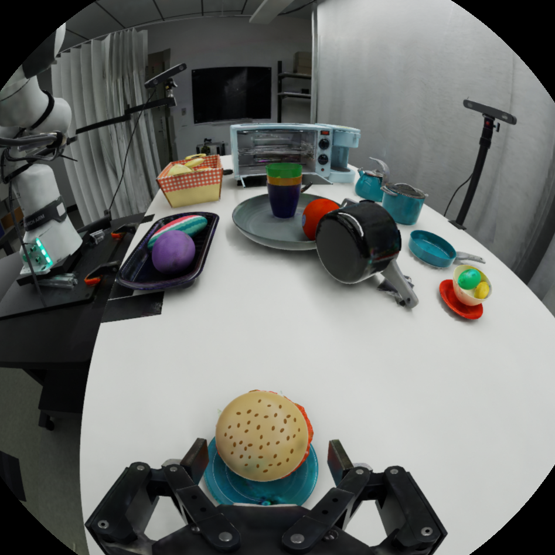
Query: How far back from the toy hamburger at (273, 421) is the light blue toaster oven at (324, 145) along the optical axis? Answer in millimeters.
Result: about 520 mm
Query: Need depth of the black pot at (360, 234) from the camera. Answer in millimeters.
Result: about 271 mm
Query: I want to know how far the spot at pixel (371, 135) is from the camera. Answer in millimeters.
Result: about 1291 mm
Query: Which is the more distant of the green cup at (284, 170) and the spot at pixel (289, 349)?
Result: the green cup at (284, 170)
